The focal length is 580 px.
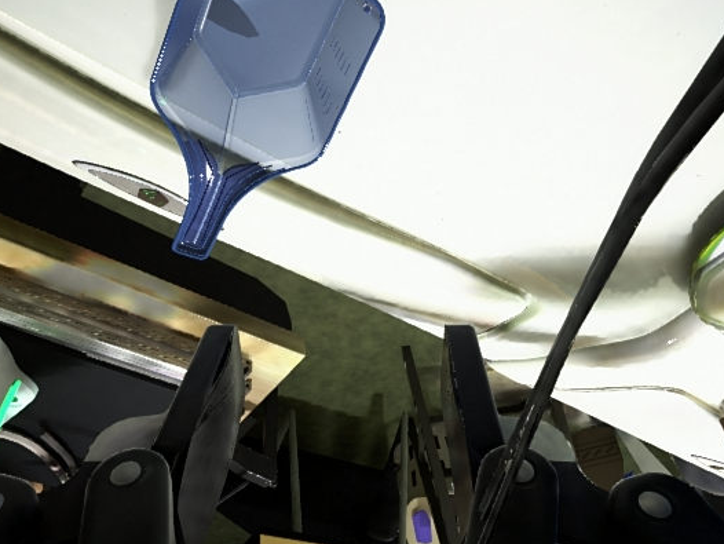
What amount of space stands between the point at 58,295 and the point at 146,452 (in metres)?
0.47

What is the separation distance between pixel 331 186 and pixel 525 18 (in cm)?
13.0

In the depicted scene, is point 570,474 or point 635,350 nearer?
point 570,474

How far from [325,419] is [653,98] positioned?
187.9 centimetres

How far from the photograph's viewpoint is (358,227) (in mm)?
350

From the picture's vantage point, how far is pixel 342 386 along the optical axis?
1936 millimetres

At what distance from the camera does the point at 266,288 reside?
717 millimetres

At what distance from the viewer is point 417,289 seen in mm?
419

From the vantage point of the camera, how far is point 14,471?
59.8 centimetres

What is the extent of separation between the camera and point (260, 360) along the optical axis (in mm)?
594

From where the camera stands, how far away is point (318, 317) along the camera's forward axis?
1713 mm

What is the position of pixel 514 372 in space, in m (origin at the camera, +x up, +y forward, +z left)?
(-0.096, 0.551, -0.146)

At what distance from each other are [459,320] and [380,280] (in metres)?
0.08

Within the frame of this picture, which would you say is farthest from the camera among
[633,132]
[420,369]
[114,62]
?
[420,369]

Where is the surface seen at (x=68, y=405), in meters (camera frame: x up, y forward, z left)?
(-0.122, 0.539, 0.268)

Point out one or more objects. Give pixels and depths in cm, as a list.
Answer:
- washing machine [132,153]: 31.4 cm
- blue scoop [288,15]: 24.8 cm

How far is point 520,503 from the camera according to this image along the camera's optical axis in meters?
0.08

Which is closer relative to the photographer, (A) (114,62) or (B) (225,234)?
(A) (114,62)
